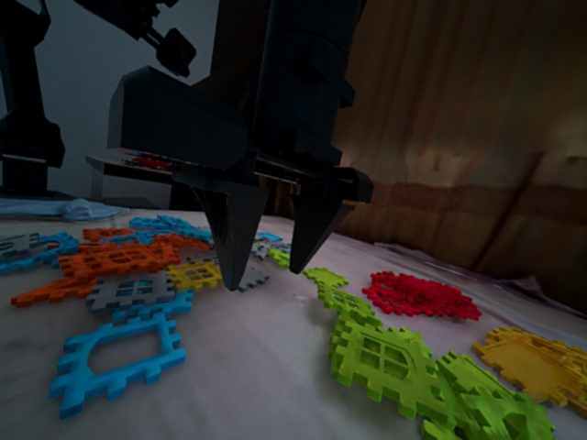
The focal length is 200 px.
- Please compute the straight-line distance between the red tile at pixel <461, 313> and the blue frame tile at pixel <73, 401>.
- 0.324 metres.
- Tell me the distance from the viewpoint to the surface at <508, 67>.
- 0.442 metres.
- Could you estimate how far the blue frame tile at pixel <73, 401> is from the camera?
- 0.086 metres.
- how far is the lime green tile at pixel <326, 279> from the lime triangle tile at pixel <480, 406> in real life
- 0.177 metres.
- How far does the camera sit from the red tile at pixel <461, 313>?
- 0.226 metres.
